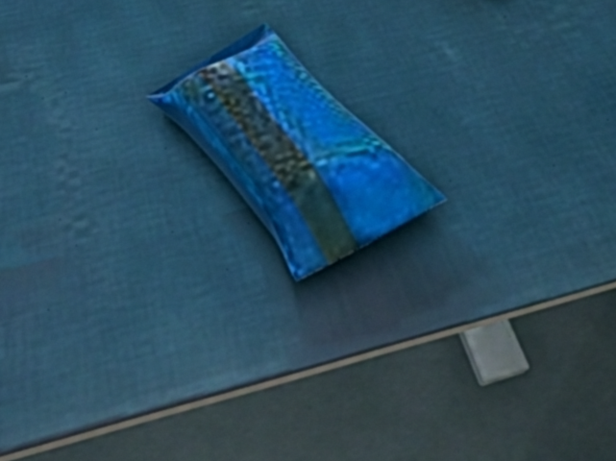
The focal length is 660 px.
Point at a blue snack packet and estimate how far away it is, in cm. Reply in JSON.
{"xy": [339, 206], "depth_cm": 21.9}
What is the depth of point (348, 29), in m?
0.295
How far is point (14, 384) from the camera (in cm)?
22.0
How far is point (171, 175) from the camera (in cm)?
25.8
